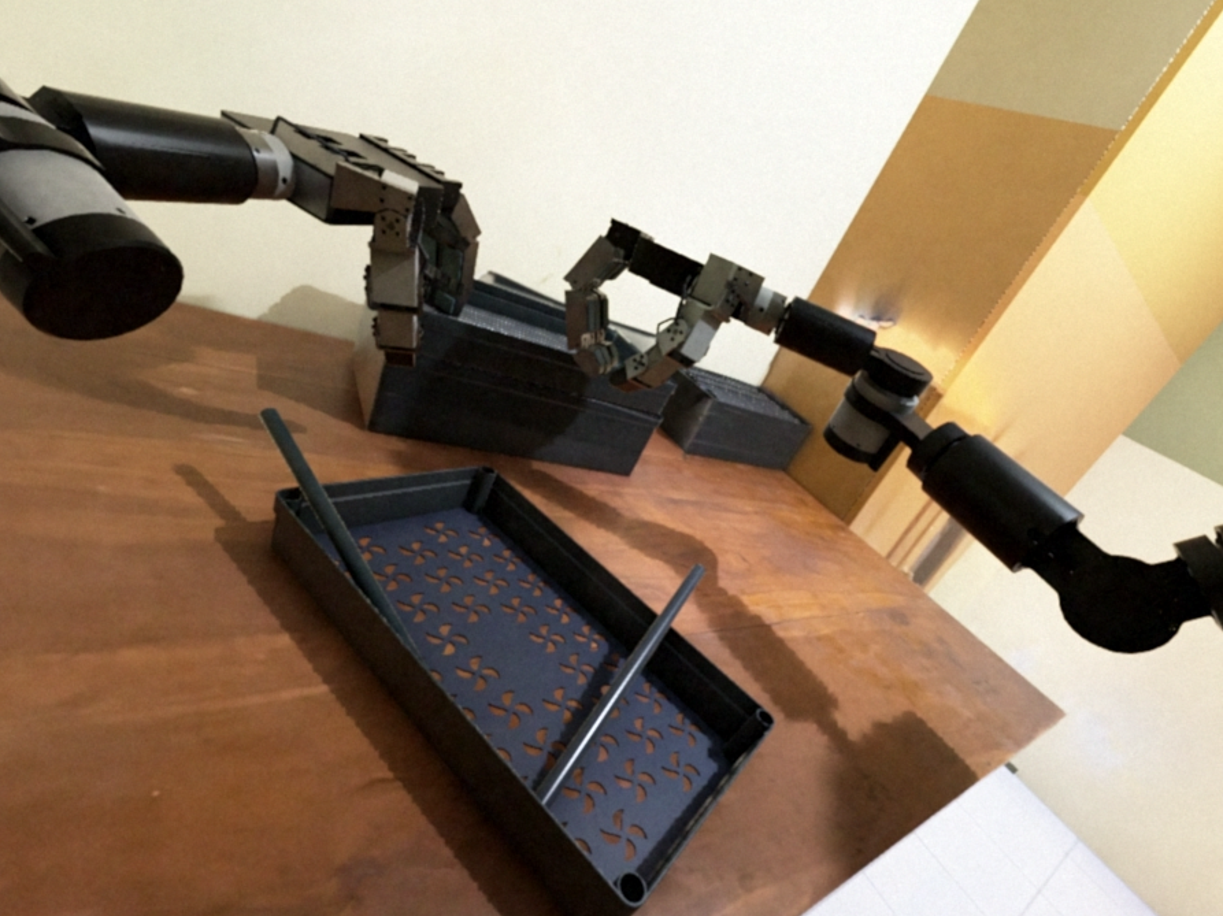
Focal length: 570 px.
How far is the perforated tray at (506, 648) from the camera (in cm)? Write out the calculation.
Real span: about 36.3 cm
Edge pixels: (395, 475), (690, 841)
Span in the image = sqrt((690 - 395)^2 + (841 - 475)^2) = 470 px
Distance from the camera = focal length * real span / span in the image = 570 * 36.3 / 470 = 44.0 cm
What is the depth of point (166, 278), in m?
0.286
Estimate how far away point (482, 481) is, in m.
0.549
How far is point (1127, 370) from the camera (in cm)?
138.5
